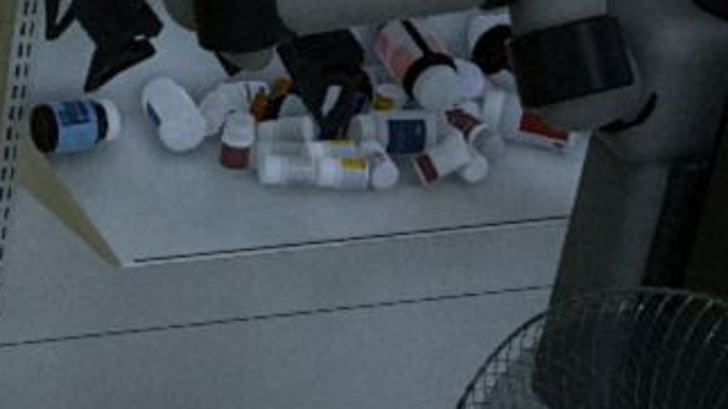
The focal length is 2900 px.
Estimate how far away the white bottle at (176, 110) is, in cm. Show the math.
Real span ≈ 4.8 cm
Endpoints: (154, 126), (191, 101)
Span in pixels = √((191 − 154)² + (126 − 101)²) = 45 px
Distance = focal length × real span ÷ span in pixels = 2900 × 4.8 ÷ 45 = 309.3 cm
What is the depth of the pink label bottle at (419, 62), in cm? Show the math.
Real span ≈ 6.3 cm
Endpoints: (395, 80), (443, 46)
Span in pixels = √((443 − 395)² + (80 − 46)²) = 59 px
Distance = focal length × real span ÷ span in pixels = 2900 × 6.3 ÷ 59 = 309.7 cm
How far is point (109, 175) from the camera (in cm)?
298.4
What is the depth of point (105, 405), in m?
3.305
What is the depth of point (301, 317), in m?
3.355
